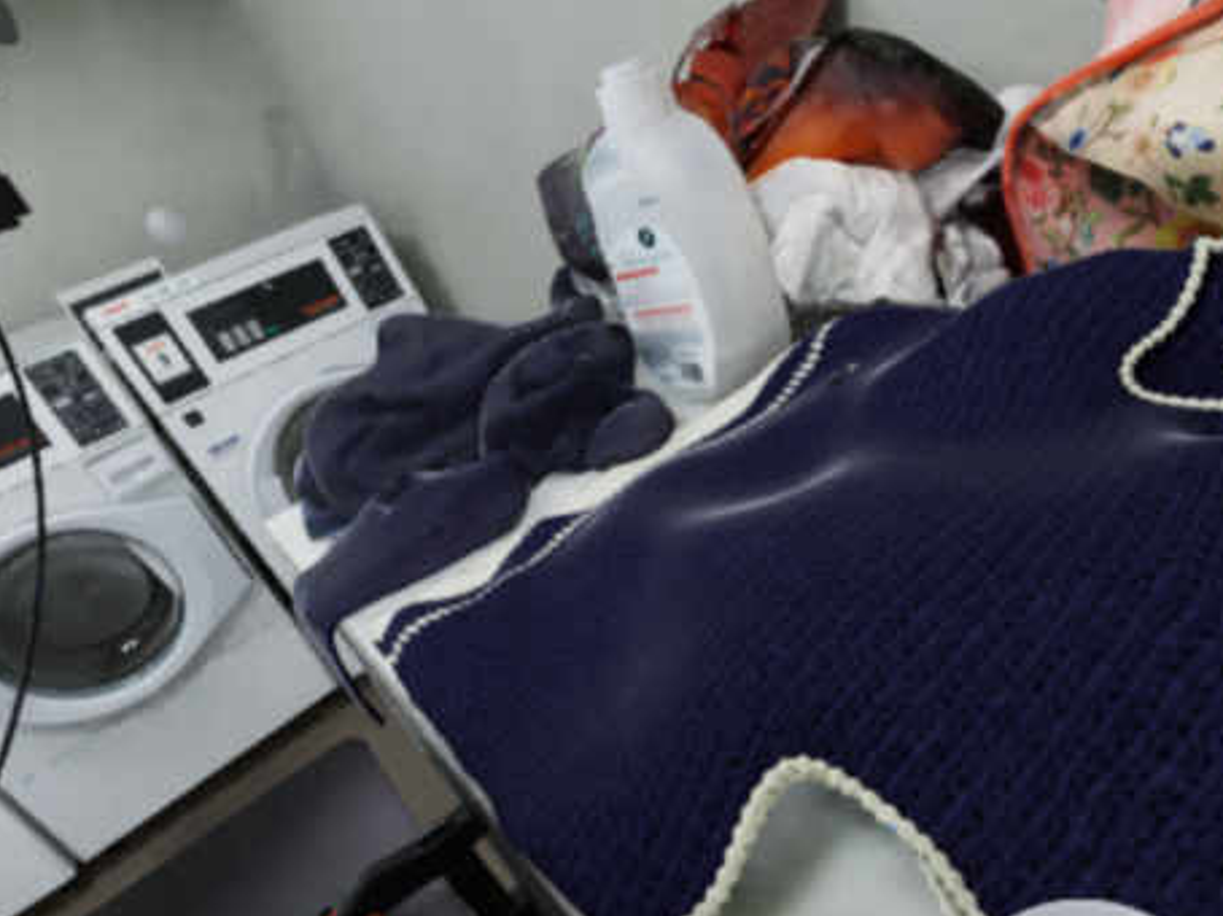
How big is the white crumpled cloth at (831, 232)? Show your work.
True size ≈ 13.8 cm
Opposite edges: (768, 235), (931, 229)
Apparent size = √((931 − 768)² + (235 − 229)²) = 163 px
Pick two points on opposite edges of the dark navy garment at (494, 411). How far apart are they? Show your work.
True size ≈ 41.7 cm
Opposite edges: (294, 610), (602, 304)
Apparent size = √((602 − 294)² + (610 − 304)²) = 434 px
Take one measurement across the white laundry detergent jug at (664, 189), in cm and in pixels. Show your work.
True size ≈ 27.3 cm
Opposite edges: (620, 65), (737, 390)
Apparent size = √((737 − 620)² + (390 − 65)²) = 345 px
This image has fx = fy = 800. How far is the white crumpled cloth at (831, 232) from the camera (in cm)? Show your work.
Distance from the camera = focal length × true size ÷ apparent size = 800 × 13.8 ÷ 163 = 67.7 cm
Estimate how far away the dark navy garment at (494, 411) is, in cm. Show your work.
Distance from the camera = focal length × true size ÷ apparent size = 800 × 41.7 ÷ 434 = 76.9 cm
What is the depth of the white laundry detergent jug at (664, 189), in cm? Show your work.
Distance from the camera = focal length × true size ÷ apparent size = 800 × 27.3 ÷ 345 = 63.3 cm
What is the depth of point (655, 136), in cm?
64.2
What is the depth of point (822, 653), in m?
0.310
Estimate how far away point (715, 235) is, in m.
0.647
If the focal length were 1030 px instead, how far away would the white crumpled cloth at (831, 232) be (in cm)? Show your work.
Distance from the camera = focal length × true size ÷ apparent size = 1030 × 13.8 ÷ 163 = 87.2 cm
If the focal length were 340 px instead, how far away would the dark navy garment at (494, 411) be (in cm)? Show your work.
Distance from the camera = focal length × true size ÷ apparent size = 340 × 41.7 ÷ 434 = 32.7 cm
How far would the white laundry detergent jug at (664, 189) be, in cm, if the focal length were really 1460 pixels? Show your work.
Distance from the camera = focal length × true size ÷ apparent size = 1460 × 27.3 ÷ 345 = 115.5 cm
